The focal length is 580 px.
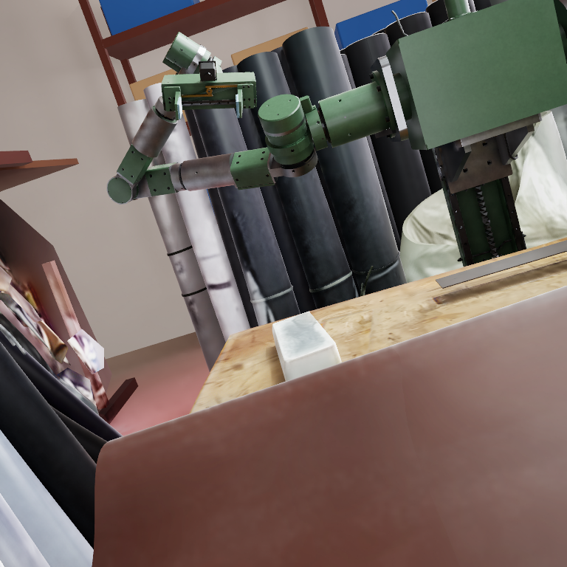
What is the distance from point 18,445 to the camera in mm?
1646

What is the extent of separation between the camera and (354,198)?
1.825m

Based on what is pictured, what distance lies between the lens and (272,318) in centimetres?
188.4

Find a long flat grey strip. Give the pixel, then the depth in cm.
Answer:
[478,270], 76.8 cm

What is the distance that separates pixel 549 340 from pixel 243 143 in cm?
157.5

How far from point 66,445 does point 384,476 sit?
158.4 centimetres

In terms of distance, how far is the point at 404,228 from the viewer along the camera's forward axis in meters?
1.992

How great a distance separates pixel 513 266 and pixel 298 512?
49.2cm

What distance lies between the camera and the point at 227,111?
1844 mm

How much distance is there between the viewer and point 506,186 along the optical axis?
1307 millimetres

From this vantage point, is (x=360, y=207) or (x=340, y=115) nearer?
(x=340, y=115)

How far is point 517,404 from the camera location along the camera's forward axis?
0.385 metres

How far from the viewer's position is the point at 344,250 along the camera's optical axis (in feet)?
6.399

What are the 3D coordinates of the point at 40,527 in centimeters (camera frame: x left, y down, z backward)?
(63.7, 64.1, -151.8)

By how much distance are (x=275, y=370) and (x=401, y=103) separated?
61.7 centimetres

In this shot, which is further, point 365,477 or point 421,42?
point 421,42

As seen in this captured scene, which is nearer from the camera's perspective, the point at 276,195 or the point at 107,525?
the point at 107,525

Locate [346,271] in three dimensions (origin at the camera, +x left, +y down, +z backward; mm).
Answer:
(-207, -40, -1895)
